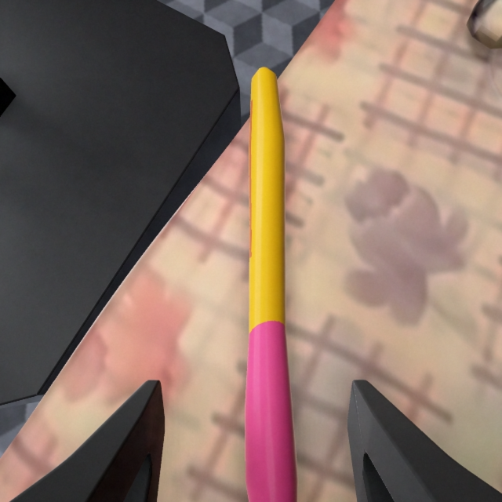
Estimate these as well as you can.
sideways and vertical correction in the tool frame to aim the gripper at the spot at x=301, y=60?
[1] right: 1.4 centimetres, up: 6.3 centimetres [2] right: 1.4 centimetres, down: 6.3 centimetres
1
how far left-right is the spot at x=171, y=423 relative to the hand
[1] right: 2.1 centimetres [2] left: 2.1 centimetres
2
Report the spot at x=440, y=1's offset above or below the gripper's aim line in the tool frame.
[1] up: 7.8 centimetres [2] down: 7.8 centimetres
1
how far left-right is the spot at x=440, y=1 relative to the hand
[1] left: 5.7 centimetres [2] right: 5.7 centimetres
2
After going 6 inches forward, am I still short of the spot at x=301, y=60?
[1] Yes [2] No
2
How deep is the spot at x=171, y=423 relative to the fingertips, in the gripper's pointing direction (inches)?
0.3 inches
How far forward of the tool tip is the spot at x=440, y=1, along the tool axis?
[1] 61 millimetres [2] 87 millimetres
2
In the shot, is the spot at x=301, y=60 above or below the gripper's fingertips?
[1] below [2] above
2
